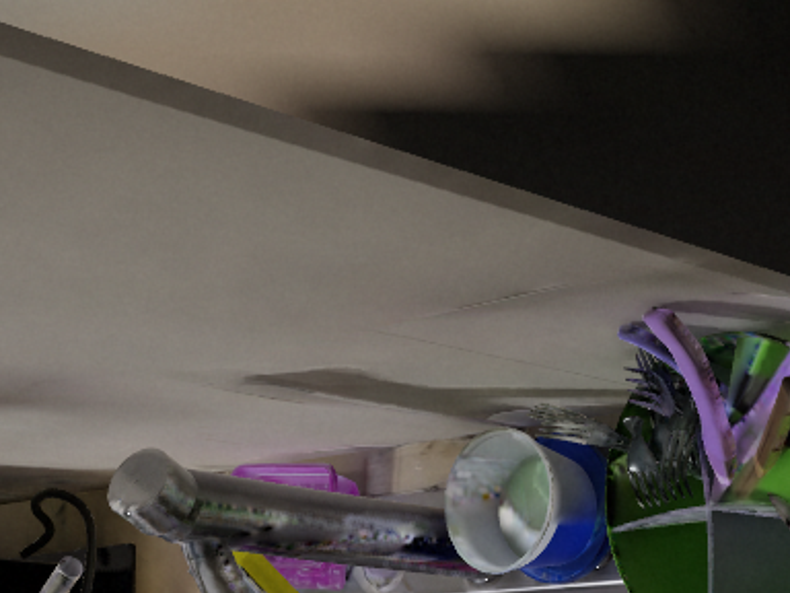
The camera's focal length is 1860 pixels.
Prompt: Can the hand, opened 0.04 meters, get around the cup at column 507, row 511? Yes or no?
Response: No.

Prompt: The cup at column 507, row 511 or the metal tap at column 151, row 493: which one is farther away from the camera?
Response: The cup.

